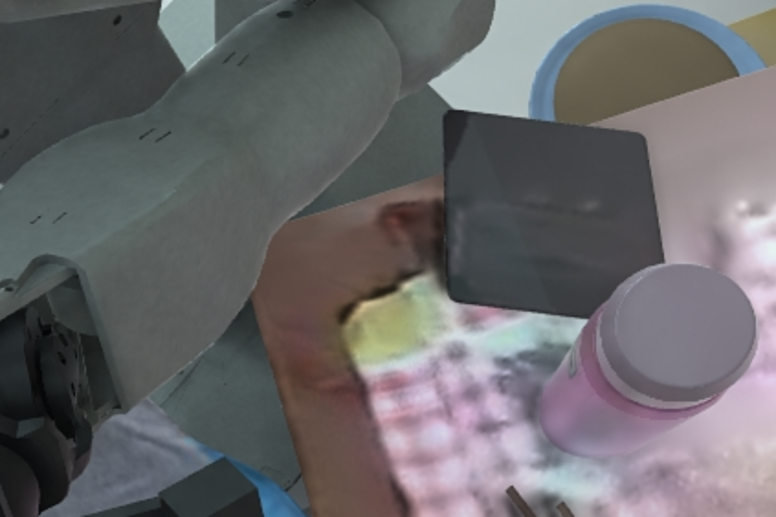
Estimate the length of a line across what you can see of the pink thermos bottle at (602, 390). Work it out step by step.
Physical span ≈ 6.7 cm
Opposite edges: (563, 361), (663, 434)
Span in pixels = √((663 - 563)² + (434 - 361)²) = 124 px
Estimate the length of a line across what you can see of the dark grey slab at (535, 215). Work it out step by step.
Physical span ≈ 15.7 cm
Opposite edges: (444, 204), (660, 231)
Span in pixels = √((660 - 444)² + (231 - 204)²) = 218 px
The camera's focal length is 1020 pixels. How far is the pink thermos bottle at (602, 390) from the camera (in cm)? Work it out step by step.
Distance from the camera = focal length · physical span / span in pixels = 1020 · 6.7 / 124 = 55.1 cm
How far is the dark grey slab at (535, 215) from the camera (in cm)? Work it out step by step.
Distance from the camera = focal length · physical span / span in pixels = 1020 · 15.7 / 218 = 73.5 cm
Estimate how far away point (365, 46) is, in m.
0.611
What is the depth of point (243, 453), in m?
1.211
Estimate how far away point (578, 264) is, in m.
0.726
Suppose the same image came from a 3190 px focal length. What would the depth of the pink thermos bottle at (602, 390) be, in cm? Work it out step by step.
Distance from the camera = focal length · physical span / span in pixels = 3190 · 6.7 / 124 = 172.4 cm
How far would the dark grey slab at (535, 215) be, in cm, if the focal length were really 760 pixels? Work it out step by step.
Distance from the camera = focal length · physical span / span in pixels = 760 · 15.7 / 218 = 54.7 cm
